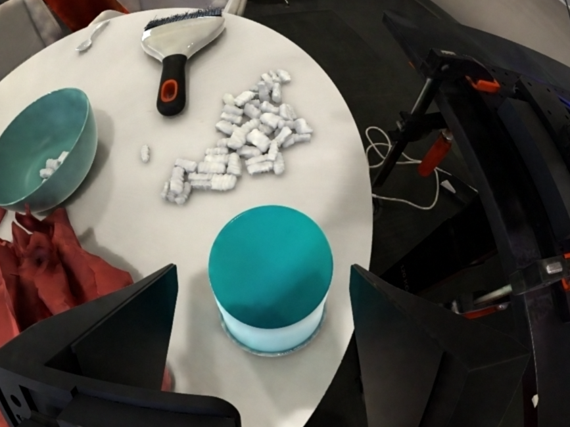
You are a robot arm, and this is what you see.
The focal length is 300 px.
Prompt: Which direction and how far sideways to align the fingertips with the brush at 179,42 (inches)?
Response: I need to move sideways to line up with the brush at 179,42, and the move is 5.2 in left.

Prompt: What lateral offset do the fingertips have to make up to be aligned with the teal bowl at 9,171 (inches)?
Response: The side offset from the fingertips to the teal bowl at 9,171 works out to 13.7 in left.

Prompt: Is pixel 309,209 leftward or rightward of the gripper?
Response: With respect to the fingers, pixel 309,209 is located on the right.

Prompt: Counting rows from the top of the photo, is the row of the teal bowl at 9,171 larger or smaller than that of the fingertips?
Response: The row number is smaller for the teal bowl at 9,171.

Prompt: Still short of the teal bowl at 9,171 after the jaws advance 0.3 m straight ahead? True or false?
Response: false

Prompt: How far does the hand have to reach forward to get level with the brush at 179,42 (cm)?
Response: Along the gripper's pointing direction, the brush at 179,42 lies ahead of the fingertips by 27.8 cm.

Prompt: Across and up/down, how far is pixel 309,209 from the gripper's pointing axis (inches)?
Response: To center pixel 309,209 on the tool axis, the gripper moves 1.6 in right and 0.5 in up.

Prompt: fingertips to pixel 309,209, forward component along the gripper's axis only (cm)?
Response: Measured along the approach axis, the fingertips are short of pixel 309,209 by 16.8 cm.

